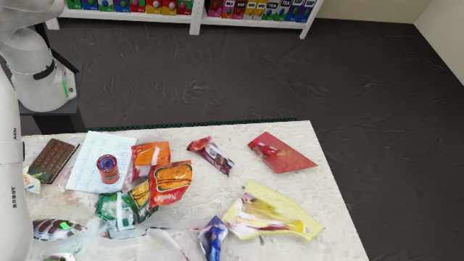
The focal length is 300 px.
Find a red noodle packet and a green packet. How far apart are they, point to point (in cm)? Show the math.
Red noodle packet: pixel (172, 187), depth ≈ 80.0 cm
Green packet: pixel (119, 217), depth ≈ 81.7 cm
Offset across the image ≈ 17.3 cm
Depth offset = 81.7 - 80.0 = 1.7 cm
Total distance = sqrt(offset across the image^2 + depth offset^2) = sqrt(17.3^2 + 1.7^2) = 17.4 cm
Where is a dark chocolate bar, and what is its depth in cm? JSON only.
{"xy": [48, 160], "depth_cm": 87.9}
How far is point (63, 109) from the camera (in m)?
0.98
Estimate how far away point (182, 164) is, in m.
0.86
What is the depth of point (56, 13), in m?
0.77
